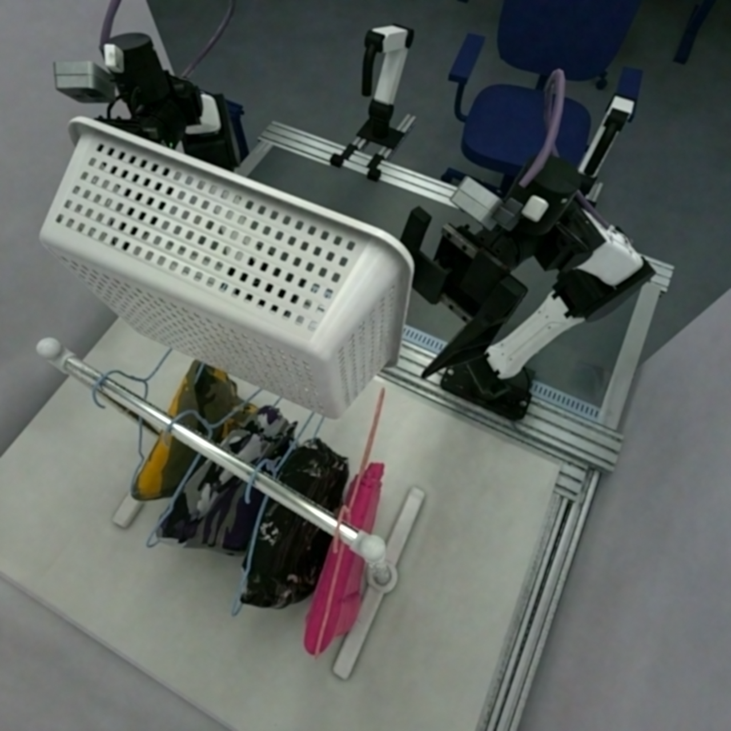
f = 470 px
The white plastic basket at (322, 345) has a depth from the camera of thirty-six centimetres.
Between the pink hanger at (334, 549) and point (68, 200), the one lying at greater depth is the pink hanger at (334, 549).
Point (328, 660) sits eighty-six centimetres from the camera.
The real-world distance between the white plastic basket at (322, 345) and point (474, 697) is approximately eighty centimetres.
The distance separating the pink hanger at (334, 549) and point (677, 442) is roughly sixty-three centimetres.
